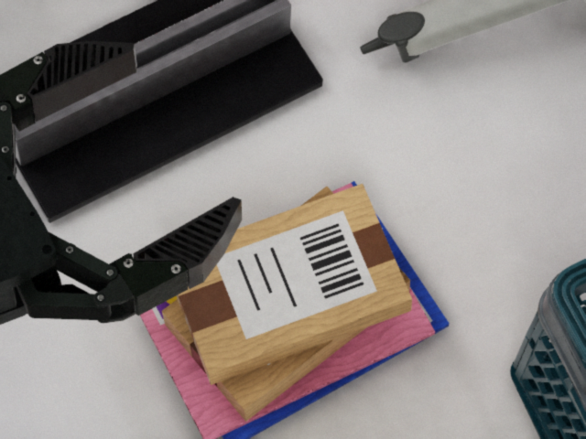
(1) Work out how far the flat blue rectangle at column 286, row 410 is from the camera's viewpoint. Give it in m. Format: JSON
Solution: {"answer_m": 1.40}
(2) From the viewpoint of this shot, is the carton at column 236, row 390 under 2 metres away? Format: JSON
Solution: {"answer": true}
(3) What distance separates the spot at pixel column 459, row 130 from the camera? Give it in m. Format: JSON
Solution: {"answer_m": 1.49}
(4) Estimate the extra distance from the camera to the spot at pixel column 247, row 20 compared with the spot at pixel column 9, row 178. Give it in m. Format: JSON
Solution: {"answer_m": 0.28}
(5) Tell me the distance between the flat blue rectangle at column 286, row 410 and the spot at pixel column 81, row 410. Give it in m. Format: JSON
Solution: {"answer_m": 0.13}
(6) Could you work out the distance between the spot at pixel column 459, row 130 and the carton at column 236, row 390? Give it in m. Format: JSON
Solution: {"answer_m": 0.25}
(7) How far back from the lens is the spot at pixel column 542, row 184? Give it in m. Format: JSON
Solution: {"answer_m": 1.47}
(8) distance the spot at pixel column 542, row 184 and the spot at pixel column 380, row 408
Give it in m. Format: JSON
Solution: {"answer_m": 0.19}
